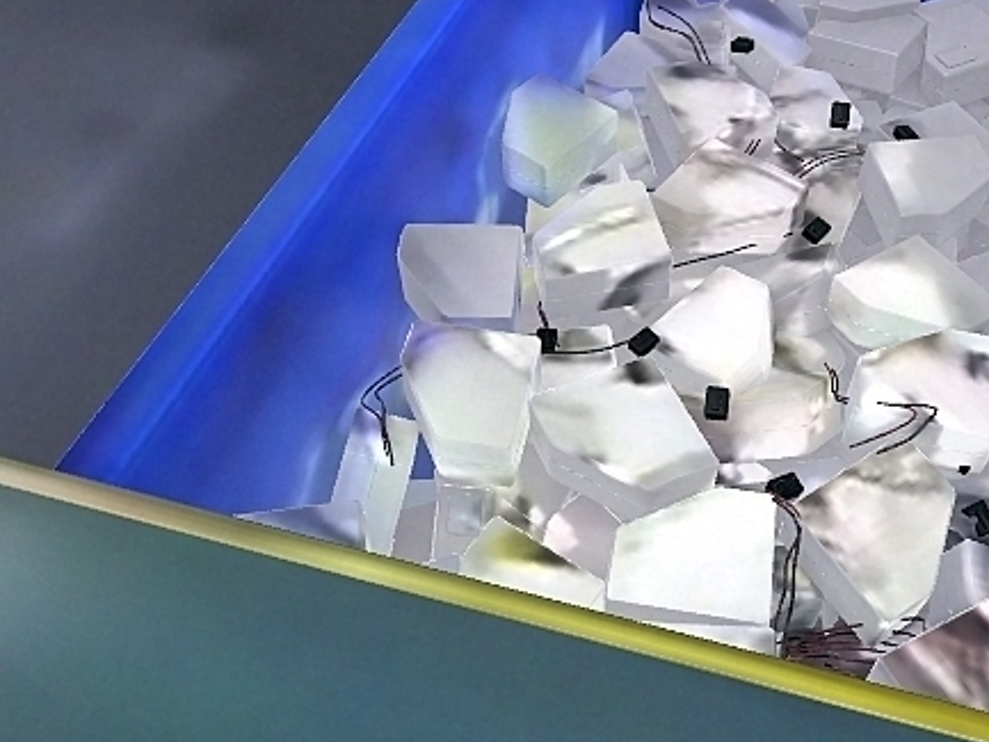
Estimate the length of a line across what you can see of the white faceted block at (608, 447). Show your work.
Actual size: about 5.2 cm
Endpoints: (548, 472), (689, 414)
Size in pixels = sqrt((689 - 548)^2 + (472 - 414)^2) = 152 px
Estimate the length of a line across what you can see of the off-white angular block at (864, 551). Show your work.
Actual size: about 5.5 cm
Endpoints: (818, 588), (949, 483)
Size in pixels = sqrt((949 - 818)^2 + (588 - 483)^2) = 168 px
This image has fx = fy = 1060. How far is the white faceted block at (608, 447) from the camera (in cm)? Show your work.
Depth = focal length * actual size / size in pixels = 1060 * 5.2 / 152 = 36.3 cm
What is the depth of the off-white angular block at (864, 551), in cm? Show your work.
Depth = focal length * actual size / size in pixels = 1060 * 5.5 / 168 = 34.7 cm
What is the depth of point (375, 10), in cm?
159.0
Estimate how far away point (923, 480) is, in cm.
35.0
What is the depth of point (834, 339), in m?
0.458
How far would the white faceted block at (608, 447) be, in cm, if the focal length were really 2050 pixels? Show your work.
Depth = focal length * actual size / size in pixels = 2050 * 5.2 / 152 = 70.1 cm
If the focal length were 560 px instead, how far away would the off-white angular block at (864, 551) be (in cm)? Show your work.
Depth = focal length * actual size / size in pixels = 560 * 5.5 / 168 = 18.3 cm
